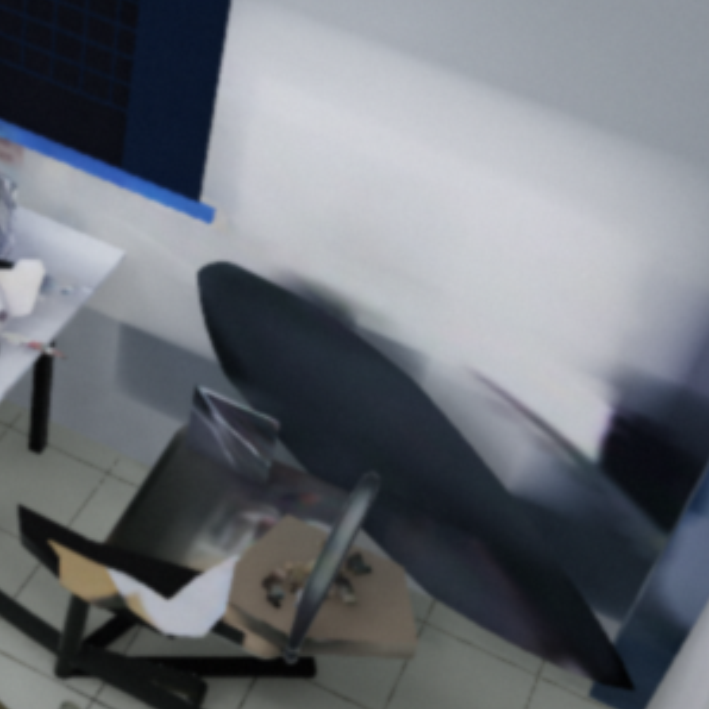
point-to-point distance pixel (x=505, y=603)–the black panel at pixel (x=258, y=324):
0.9 metres
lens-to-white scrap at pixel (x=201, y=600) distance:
3.1 metres
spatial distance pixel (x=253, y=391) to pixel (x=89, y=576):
0.6 metres
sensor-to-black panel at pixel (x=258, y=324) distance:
3.3 metres
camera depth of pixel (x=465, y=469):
3.3 metres
